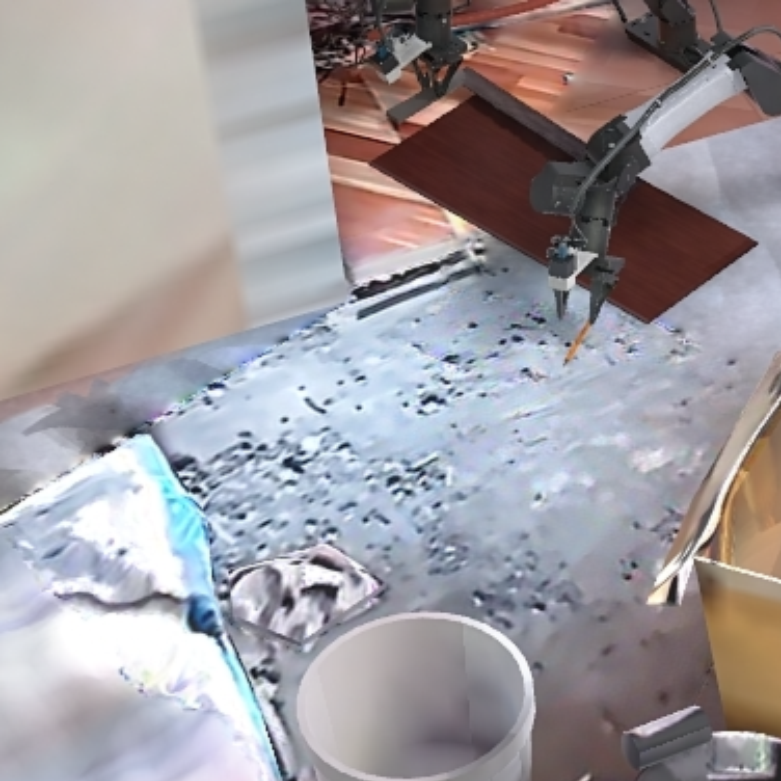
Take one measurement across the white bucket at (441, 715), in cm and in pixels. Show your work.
Actual span ≈ 26.3 cm
Opposite edges: (305, 750), (531, 729)
Span in the image = sqrt((531 - 305)^2 + (750 - 729)^2) = 227 px
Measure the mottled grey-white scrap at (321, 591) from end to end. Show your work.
Actual span ≈ 20.0 cm
Opposite edges: (232, 616), (375, 577)
Span in the image = sqrt((375 - 232)^2 + (616 - 577)^2) = 148 px
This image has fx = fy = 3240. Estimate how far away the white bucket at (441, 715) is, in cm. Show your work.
Distance = focal length * actual span / span in the image = 3240 * 26.3 / 227 = 375.4 cm
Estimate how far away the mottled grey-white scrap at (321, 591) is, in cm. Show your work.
Distance = focal length * actual span / span in the image = 3240 * 20.0 / 148 = 437.8 cm
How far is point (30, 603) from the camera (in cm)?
437.7
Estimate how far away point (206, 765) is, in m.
4.14
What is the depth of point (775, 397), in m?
4.28
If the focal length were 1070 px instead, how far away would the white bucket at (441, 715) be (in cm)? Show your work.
Distance = focal length * actual span / span in the image = 1070 * 26.3 / 227 = 124.0 cm
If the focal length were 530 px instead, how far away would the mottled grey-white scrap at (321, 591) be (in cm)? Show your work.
Distance = focal length * actual span / span in the image = 530 * 20.0 / 148 = 71.6 cm
